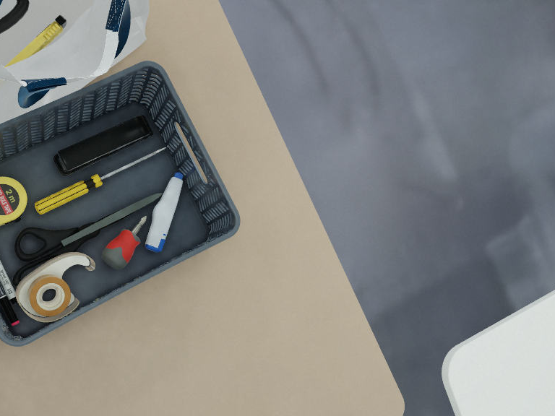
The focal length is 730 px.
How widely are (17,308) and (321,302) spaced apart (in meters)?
0.403

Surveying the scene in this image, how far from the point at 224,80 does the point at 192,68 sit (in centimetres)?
4.7

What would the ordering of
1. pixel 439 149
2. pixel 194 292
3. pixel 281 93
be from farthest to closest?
1. pixel 439 149
2. pixel 281 93
3. pixel 194 292

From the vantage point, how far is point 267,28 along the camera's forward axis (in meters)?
2.025

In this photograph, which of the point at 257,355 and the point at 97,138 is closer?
the point at 97,138

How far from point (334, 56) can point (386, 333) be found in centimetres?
79.4

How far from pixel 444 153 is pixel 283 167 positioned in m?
1.248

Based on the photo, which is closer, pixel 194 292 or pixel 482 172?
pixel 194 292

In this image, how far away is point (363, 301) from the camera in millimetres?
2022

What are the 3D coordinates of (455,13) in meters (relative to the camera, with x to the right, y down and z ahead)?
(0.546, -0.597, 2.249)

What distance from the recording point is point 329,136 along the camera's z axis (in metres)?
2.049

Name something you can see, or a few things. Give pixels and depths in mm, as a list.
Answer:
- black handled scissors (53, 237): 890 mm
- correction tape (168, 204): 942 mm
- stubby screwdriver (118, 246): 895 mm
- long screwdriver (80, 185): 905 mm
- black stapler (122, 136): 906 mm
- tape dispenser (30, 289): 859 mm

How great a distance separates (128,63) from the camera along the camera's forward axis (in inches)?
38.08

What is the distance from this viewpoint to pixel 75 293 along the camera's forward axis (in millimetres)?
905

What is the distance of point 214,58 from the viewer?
1.010 meters

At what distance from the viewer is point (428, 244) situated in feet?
6.942

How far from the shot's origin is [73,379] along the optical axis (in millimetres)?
894

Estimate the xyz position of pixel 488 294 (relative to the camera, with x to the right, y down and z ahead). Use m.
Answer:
(0.620, 0.254, 2.164)
